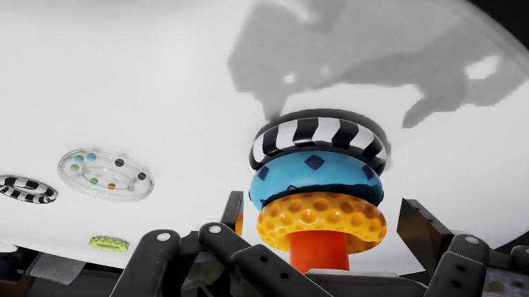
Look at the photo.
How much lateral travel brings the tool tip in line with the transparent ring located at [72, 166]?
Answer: 19.5cm to the left
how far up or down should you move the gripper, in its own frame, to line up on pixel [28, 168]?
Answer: 2.6cm down
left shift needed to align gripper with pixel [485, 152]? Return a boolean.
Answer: false
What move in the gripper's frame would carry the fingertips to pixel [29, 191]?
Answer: 32.3cm to the left, then 7.2cm down, then 16.3cm forward
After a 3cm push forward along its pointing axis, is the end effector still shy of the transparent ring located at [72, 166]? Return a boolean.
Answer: true
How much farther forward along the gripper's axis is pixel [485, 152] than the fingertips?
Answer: approximately 6.3cm
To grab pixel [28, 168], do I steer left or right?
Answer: left
